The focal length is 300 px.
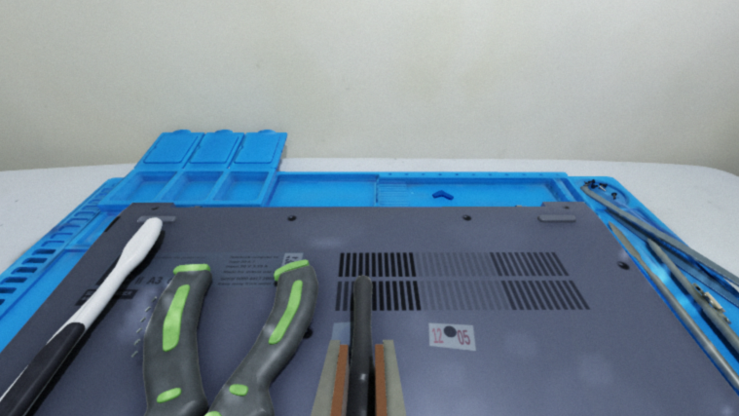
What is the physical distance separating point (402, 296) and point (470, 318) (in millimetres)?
36

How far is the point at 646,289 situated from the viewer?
16.3 cm

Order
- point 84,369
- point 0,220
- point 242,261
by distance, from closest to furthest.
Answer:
1. point 84,369
2. point 242,261
3. point 0,220

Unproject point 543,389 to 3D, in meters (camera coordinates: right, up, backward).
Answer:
(0.074, -0.077, -0.126)

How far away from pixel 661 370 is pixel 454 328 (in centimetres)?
9.0

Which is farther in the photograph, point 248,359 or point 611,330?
point 611,330

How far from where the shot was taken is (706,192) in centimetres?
26.7

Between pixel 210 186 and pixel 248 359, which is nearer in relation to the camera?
pixel 248 359

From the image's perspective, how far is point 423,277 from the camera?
17.0 centimetres

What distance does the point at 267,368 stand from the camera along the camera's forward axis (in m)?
0.122

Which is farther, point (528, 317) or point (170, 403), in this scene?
point (528, 317)

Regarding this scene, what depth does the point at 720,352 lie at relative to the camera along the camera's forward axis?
0.155m

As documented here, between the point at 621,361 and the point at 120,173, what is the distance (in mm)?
403

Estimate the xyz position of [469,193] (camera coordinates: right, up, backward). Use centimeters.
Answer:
(8.9, 1.3, -26.2)

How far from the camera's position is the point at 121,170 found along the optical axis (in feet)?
0.964

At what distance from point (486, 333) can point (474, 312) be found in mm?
12

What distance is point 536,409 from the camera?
0.120 meters

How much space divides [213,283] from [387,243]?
0.341ft

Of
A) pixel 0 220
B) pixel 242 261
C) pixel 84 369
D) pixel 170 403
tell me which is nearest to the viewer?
pixel 170 403

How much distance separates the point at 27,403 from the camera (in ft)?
0.377

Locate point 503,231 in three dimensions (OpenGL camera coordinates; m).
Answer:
(0.090, -0.016, -0.198)

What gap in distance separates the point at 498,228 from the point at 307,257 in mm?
128

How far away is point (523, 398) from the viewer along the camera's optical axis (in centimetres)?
12.3
